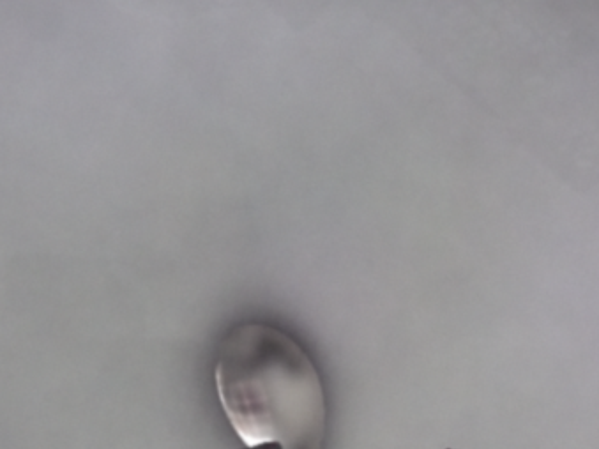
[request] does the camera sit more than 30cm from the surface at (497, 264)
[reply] no
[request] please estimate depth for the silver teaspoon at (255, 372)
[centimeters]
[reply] approximately 17.2cm
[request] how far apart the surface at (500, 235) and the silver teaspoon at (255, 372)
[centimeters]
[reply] approximately 9.2cm
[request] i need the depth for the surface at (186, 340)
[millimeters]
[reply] approximately 181mm
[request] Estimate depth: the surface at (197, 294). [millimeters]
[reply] approximately 183mm
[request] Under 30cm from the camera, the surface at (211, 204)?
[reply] yes
